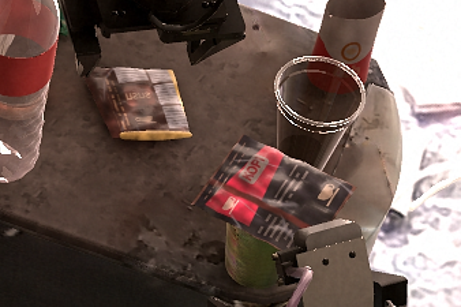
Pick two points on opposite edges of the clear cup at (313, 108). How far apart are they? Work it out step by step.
Real size ≈ 6.9 cm
Edges: (274, 82), (346, 130)
Size in the image = sqrt((346 - 274)^2 + (130 - 82)^2) = 87 px
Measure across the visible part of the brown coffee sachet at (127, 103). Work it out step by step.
Real size ≈ 7.3 cm
Edges: (95, 103), (182, 103)
Size in the image = 182 - 95 = 87 px
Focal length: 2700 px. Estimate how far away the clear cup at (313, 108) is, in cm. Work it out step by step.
Distance from the camera = focal length * real size / size in the image = 2700 * 6.9 / 87 = 214.1 cm
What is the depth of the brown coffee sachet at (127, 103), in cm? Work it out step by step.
Distance from the camera = focal length * real size / size in the image = 2700 * 7.3 / 87 = 226.6 cm
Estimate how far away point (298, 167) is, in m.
2.103
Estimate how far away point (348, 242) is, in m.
1.824
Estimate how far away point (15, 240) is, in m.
2.165
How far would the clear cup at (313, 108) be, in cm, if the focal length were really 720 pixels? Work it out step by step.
Distance from the camera = focal length * real size / size in the image = 720 * 6.9 / 87 = 57.1 cm
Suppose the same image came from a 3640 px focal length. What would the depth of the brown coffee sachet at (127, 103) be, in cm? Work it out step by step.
Distance from the camera = focal length * real size / size in the image = 3640 * 7.3 / 87 = 305.4 cm
